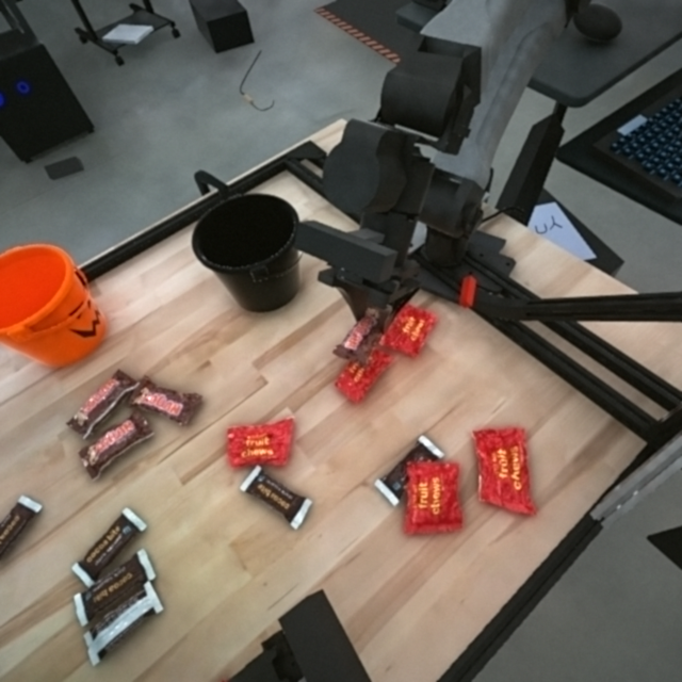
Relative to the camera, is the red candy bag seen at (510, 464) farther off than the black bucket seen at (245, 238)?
Nope
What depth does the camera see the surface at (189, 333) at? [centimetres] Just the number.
63.1
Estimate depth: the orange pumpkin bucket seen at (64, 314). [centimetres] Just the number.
55.5
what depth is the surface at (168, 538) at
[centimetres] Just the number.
47.8
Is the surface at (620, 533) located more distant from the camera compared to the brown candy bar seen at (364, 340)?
Yep
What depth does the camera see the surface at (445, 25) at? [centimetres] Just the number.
37.0
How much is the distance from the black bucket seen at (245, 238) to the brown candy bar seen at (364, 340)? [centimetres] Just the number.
27.6
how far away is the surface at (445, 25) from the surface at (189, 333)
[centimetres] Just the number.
48.9
